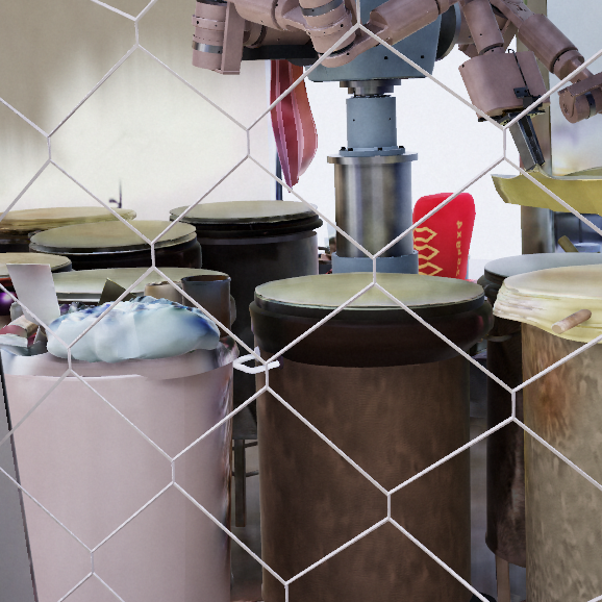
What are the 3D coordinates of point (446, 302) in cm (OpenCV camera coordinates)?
(23.9, 0.3, 230.2)

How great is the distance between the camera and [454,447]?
2396mm

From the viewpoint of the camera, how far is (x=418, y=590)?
2.379 metres

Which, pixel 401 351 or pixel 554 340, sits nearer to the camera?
pixel 554 340

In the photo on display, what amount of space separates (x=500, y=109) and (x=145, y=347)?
0.743m

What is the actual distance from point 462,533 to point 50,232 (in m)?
1.437

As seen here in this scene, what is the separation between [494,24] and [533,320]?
550mm

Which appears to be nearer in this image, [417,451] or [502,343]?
[417,451]

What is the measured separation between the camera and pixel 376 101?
2.763m

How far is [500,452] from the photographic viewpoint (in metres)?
2.680

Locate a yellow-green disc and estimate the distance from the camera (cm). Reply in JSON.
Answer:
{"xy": [262, 208], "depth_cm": 375.2}

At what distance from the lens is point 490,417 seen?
2.722 metres

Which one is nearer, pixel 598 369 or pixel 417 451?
pixel 598 369

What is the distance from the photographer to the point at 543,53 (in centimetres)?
288.2

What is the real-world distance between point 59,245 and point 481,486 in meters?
1.484

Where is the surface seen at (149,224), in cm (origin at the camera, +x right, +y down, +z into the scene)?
(-37.7, -19.0, 347.6)

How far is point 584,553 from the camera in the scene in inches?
83.04

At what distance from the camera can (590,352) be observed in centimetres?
206.0
